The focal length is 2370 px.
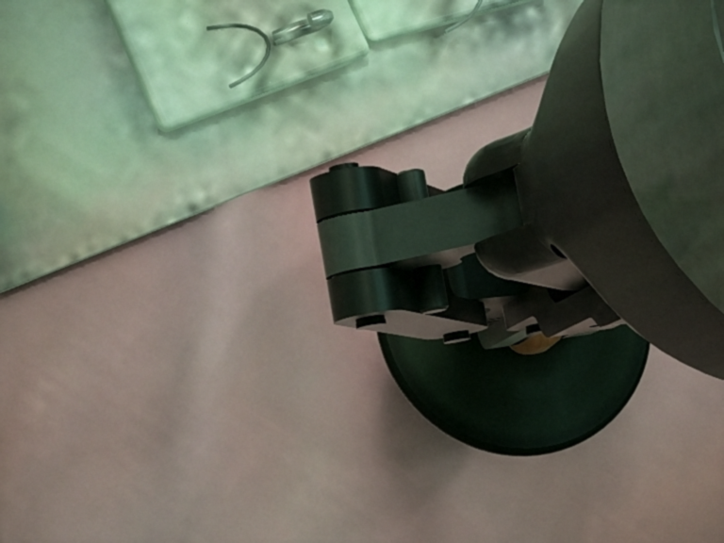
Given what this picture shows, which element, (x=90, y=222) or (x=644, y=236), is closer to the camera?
(x=644, y=236)

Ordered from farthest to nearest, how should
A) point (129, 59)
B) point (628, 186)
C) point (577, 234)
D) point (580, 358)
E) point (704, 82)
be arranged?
point (129, 59), point (580, 358), point (577, 234), point (628, 186), point (704, 82)

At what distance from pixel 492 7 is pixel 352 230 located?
173 millimetres

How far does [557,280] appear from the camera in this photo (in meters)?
0.390

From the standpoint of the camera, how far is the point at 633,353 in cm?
49.8

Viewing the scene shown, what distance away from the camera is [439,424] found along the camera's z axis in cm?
48.5

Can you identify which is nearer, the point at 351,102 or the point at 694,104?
the point at 694,104

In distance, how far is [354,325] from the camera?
39.5 centimetres

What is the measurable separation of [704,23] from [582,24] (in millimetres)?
74

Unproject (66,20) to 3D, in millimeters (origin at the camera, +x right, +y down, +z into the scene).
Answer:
(-65, -56, 525)

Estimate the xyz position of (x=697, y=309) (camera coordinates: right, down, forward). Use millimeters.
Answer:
(47, 5, 331)

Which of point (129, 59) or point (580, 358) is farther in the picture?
point (129, 59)

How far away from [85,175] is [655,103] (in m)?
0.246

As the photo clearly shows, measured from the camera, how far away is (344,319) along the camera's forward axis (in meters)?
0.384

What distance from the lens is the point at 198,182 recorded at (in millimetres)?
526

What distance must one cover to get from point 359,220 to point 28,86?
6.23 inches

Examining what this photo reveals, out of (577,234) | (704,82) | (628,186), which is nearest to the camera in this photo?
(704,82)

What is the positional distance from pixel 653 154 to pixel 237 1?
245mm

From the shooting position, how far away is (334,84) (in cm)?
53.7

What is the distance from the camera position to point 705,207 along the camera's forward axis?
29.1 cm

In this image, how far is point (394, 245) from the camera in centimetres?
38.2

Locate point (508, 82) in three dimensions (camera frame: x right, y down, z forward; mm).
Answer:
(34, -44, 547)

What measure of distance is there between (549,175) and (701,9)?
80 mm
